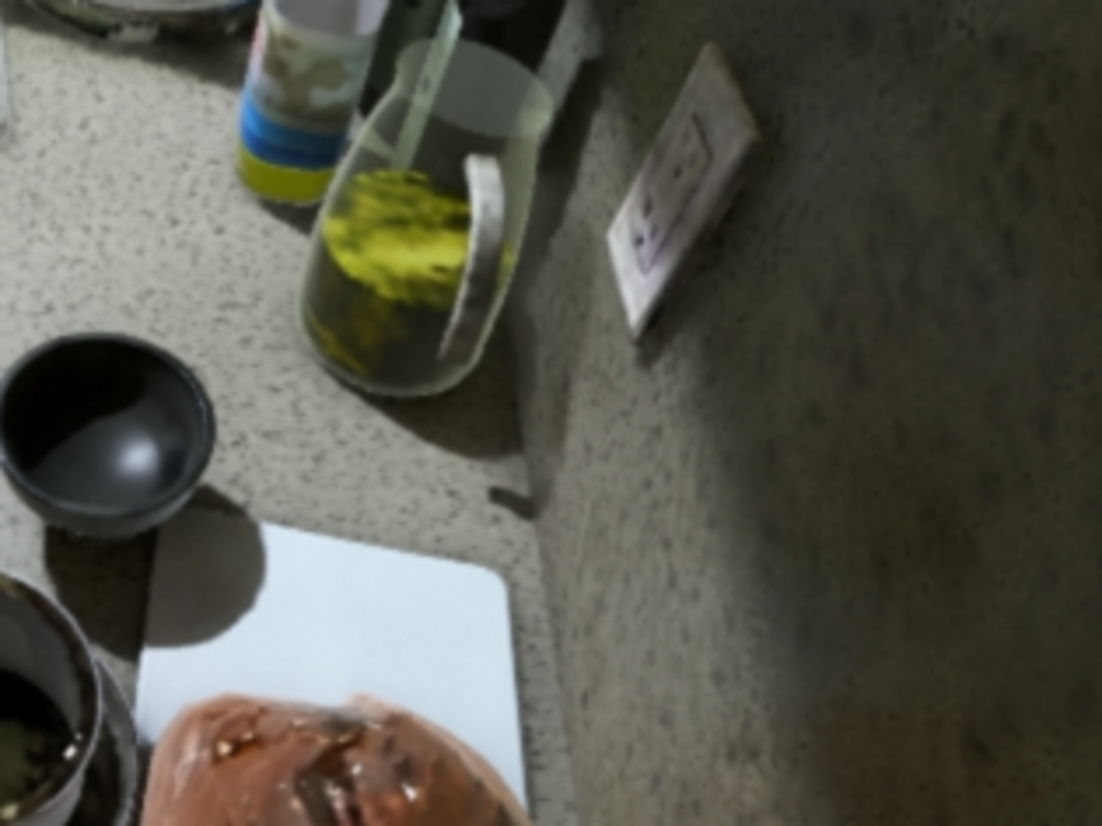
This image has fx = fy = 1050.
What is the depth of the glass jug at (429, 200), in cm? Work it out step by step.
Actual span ≈ 18.9 cm
Endpoints: (367, 387), (481, 45)
Apparent span = √((481 - 367)² + (387 - 45)²) = 360 px
Distance = focal length · actual span / apparent span = 1050 · 18.9 / 360 = 55.1 cm
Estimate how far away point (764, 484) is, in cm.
34.8
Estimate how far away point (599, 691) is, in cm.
43.3
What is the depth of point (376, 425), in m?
0.554
